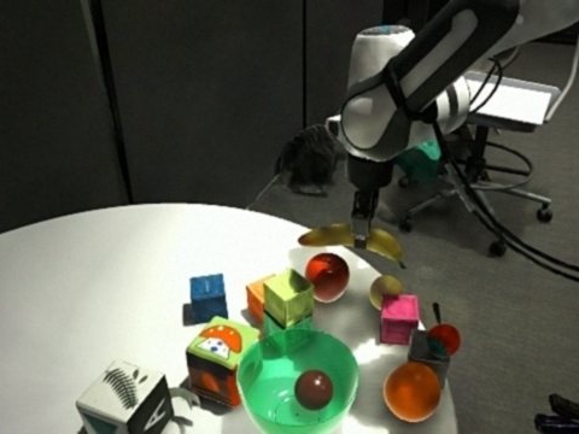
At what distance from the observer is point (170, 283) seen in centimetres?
92.3

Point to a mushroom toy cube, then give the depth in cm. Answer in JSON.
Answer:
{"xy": [217, 349], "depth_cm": 67.9}

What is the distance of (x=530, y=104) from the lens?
205.6cm

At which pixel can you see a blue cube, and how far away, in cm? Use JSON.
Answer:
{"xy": [212, 289], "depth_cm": 82.5}

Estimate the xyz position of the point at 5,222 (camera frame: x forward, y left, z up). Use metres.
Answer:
(1.292, 0.699, -0.013)

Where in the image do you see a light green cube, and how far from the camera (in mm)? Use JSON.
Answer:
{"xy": [291, 306], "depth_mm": 738}

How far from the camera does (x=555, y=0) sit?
0.462 m

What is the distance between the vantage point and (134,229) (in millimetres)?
1073

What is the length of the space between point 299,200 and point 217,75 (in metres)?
0.817

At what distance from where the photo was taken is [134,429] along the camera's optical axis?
609 millimetres

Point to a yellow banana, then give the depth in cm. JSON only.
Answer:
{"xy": [333, 232], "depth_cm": 87.7}

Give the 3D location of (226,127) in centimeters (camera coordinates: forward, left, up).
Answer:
(214.0, 26.0, 37.0)

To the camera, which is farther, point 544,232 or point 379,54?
point 544,232

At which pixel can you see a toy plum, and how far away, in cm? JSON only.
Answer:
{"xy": [320, 391], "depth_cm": 66.2}

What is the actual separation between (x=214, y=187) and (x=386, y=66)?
1.637 metres

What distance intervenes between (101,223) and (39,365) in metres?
0.384

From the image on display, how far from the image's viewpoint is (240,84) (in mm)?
2183

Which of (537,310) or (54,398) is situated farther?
(537,310)

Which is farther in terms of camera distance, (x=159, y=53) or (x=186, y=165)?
(x=186, y=165)

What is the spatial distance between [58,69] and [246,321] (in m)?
0.899

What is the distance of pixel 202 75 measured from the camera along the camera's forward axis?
189.3cm

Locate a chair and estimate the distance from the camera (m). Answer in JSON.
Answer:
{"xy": [479, 164], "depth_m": 2.294}

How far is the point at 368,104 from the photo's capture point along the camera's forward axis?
595 mm
